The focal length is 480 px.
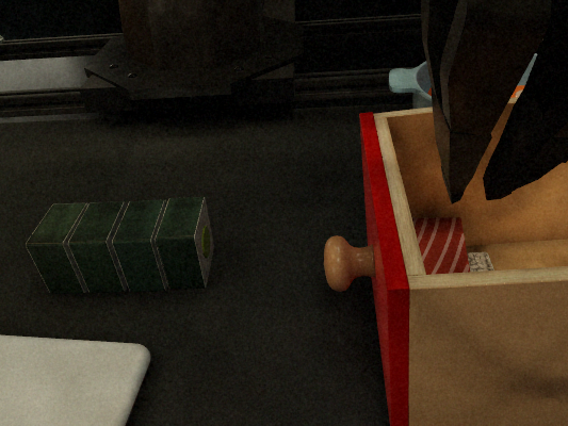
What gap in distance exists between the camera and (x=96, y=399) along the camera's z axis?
20.2cm

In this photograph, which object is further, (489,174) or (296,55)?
(296,55)

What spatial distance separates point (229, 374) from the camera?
0.219 meters

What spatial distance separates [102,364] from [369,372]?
12.2 cm

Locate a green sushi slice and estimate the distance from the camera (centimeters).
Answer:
(134, 250), 24.4 centimeters

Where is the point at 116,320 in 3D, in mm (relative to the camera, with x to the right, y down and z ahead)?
(-88, 56, 249)

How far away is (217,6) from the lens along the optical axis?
391mm

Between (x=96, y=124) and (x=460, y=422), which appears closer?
(x=460, y=422)

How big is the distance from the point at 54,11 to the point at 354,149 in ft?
1.484

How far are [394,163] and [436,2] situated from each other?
60mm

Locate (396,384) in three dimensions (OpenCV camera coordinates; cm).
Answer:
(3.9, 5.9, 16.5)

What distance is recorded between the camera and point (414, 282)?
0.138m

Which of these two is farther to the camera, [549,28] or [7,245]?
[7,245]

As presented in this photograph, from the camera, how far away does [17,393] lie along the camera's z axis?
0.207 meters

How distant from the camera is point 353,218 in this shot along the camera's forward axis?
0.305 meters

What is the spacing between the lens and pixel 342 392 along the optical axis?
0.686 ft

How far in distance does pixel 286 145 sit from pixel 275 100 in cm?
4.8

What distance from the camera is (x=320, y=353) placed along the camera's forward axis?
0.226m
